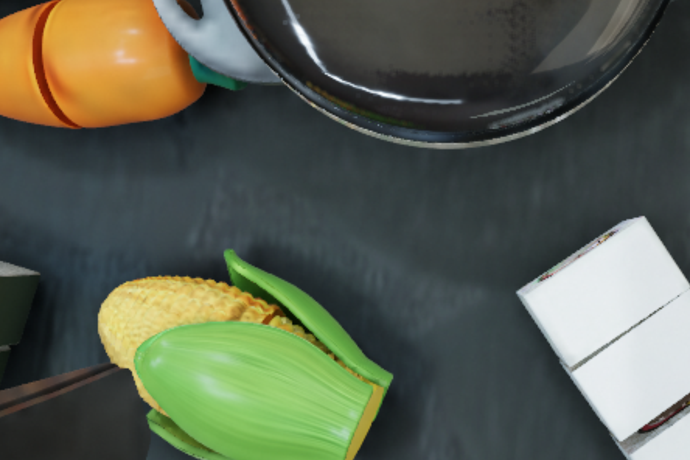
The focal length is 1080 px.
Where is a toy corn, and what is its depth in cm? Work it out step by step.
Pixel: (305, 404)
Edges: (138, 348), (355, 431)
Apparent span = √((355 - 138)² + (431 - 348)²) = 232 px
Actual span ≈ 5.6 cm
Distance from the camera = focal length × actual span / apparent span = 1080 × 5.6 / 232 = 26.1 cm
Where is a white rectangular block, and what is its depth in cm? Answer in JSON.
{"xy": [633, 376], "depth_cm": 26.9}
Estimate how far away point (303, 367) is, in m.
0.264
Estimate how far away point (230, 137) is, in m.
0.307
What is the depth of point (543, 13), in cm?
24.1
